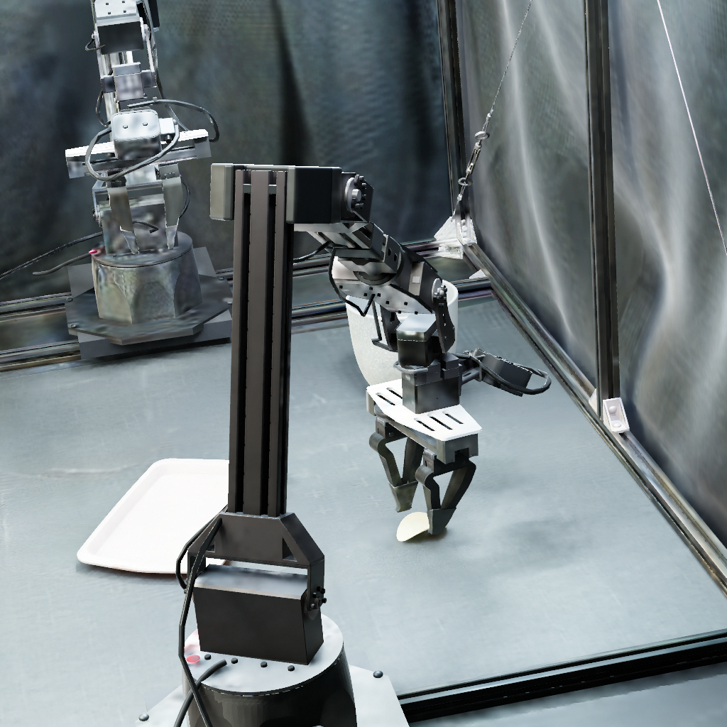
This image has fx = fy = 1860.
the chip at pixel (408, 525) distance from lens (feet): 5.8
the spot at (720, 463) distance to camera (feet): 5.5
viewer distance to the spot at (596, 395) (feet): 6.4
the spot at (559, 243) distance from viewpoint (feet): 6.9
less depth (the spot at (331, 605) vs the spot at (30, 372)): spot at (331, 605)
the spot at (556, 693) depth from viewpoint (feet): 5.0
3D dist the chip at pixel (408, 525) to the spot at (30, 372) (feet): 2.1
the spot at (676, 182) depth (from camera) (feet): 5.6
